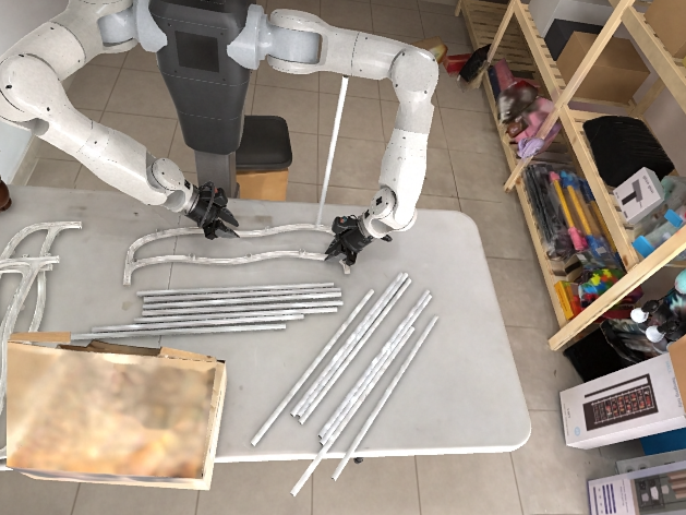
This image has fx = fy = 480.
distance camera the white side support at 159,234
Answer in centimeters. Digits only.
126.7

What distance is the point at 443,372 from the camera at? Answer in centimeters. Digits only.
119.0

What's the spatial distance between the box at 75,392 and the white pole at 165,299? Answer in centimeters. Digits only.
39.6

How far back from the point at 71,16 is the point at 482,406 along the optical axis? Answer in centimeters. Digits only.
23.5

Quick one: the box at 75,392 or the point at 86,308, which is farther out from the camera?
point at 86,308

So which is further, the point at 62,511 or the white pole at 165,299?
point at 62,511

